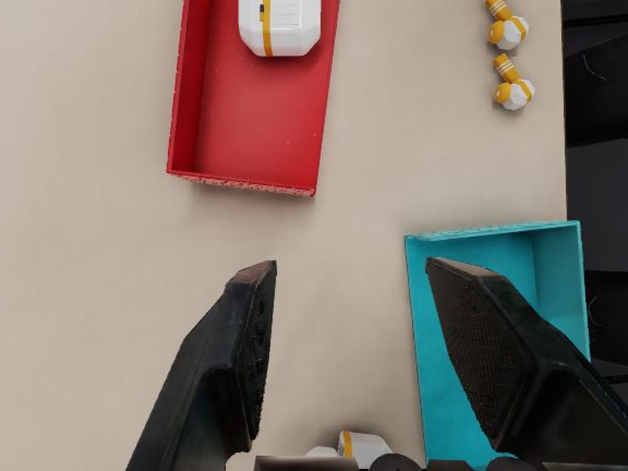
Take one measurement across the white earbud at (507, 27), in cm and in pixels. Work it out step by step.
Actual size ≈ 2.4 cm
Edge pixels: (506, 6), (510, 50)
Size in the image = sqrt((510 - 506)^2 + (50 - 6)^2) = 44 px
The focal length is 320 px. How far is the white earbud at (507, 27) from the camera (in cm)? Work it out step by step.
Depth = focal length * actual size / size in the image = 320 * 2.4 / 44 = 17.5 cm
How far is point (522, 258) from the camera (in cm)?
18.6
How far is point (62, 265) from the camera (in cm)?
19.0
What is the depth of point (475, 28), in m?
0.183
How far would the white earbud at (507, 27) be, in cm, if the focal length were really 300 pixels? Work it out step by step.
Depth = focal length * actual size / size in the image = 300 * 2.4 / 44 = 16.4 cm
